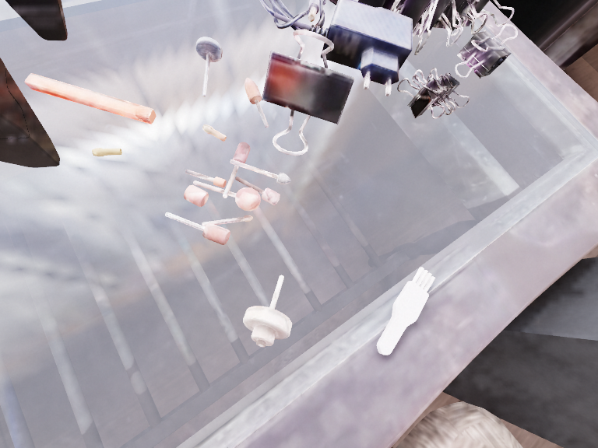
- Is point 556,93 less than 50 cm away from where the picture was taken?
- Yep
- what depth is the large black binder clip @ 320,89 at
- Around 17.9 cm.
- With point 410,311 as zero, what's the depth of point 532,229?
- Approximately 4.7 cm.
